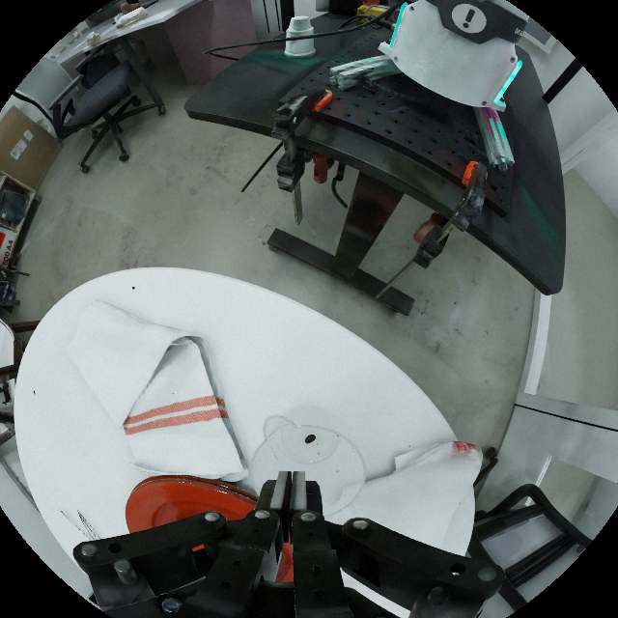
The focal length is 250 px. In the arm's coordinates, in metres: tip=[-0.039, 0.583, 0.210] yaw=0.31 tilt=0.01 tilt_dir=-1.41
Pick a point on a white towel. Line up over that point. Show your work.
White towel: at (197, 441)
Spot straight below the gripper: (300, 417)
Gap right in the image ≈ -0.106 m
Gap up in the image ≈ -0.029 m
Image right, in the arm's axes = (cos(yaw), sin(yaw)) = (cos(0.31), sin(0.31)) = (0.952, 0.305)
Image up, in the arm's axes = (-sin(yaw), cos(yaw)) = (-0.305, 0.952)
Move = gap right × image right + gap up × image up = -0.106 × (0.952, 0.305) + (-0.029) × (-0.305, 0.952) = (-0.092, -0.060) m
New position = tip + move = (-0.039, 0.583) + (-0.092, -0.060) = (-0.131, 0.523) m
Distance to move = √((-0.092)² + (-0.060)²) = 0.110 m
Already lined up (within 0.02 m)? 0.110 ≥ 0.02, so no
